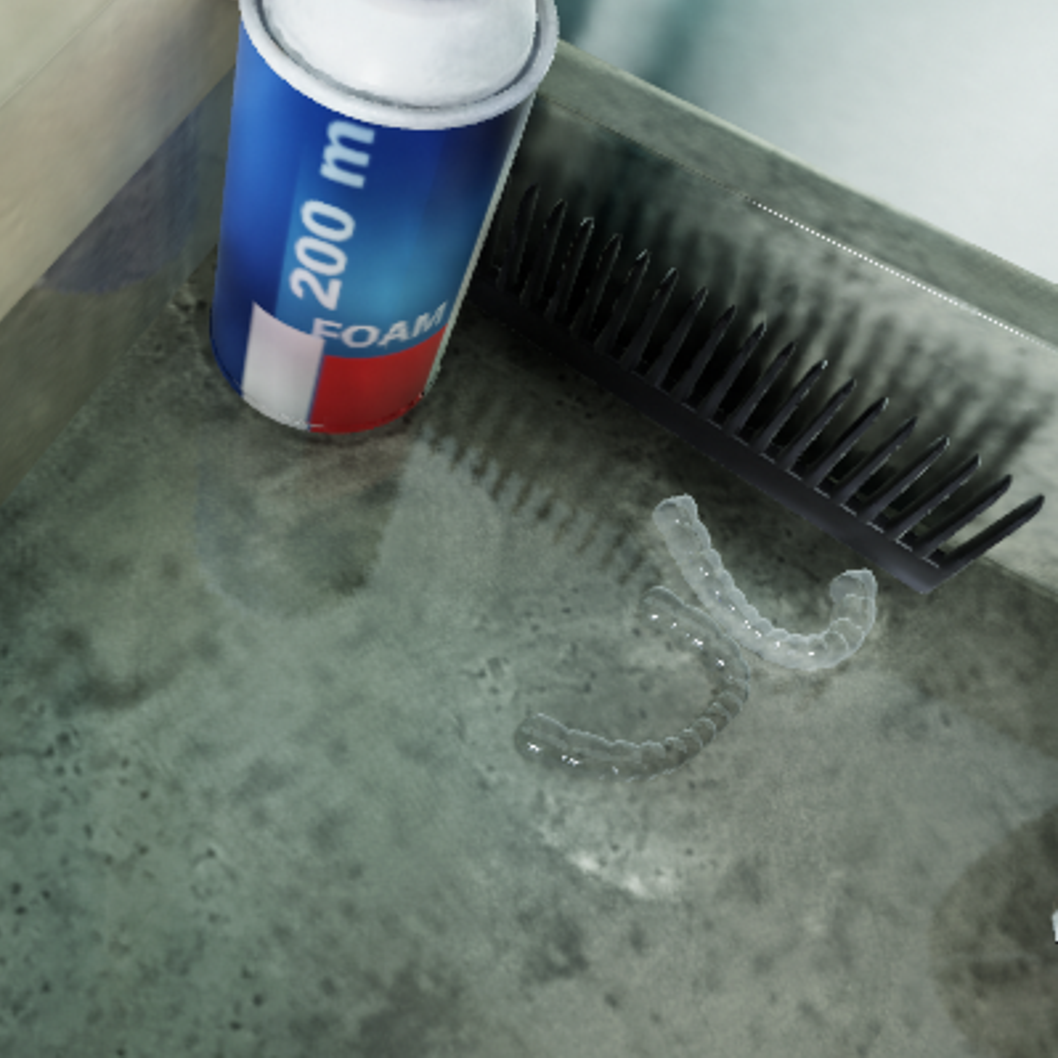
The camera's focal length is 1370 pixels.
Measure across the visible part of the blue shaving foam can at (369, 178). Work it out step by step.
Real size ≈ 6.0 cm
Endpoints: (228, 142), (495, 210)
Size in the image = √((495 − 228)² + (210 − 142)²) = 276 px
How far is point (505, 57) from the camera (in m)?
0.263
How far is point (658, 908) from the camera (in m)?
0.300
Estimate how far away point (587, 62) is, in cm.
33.4
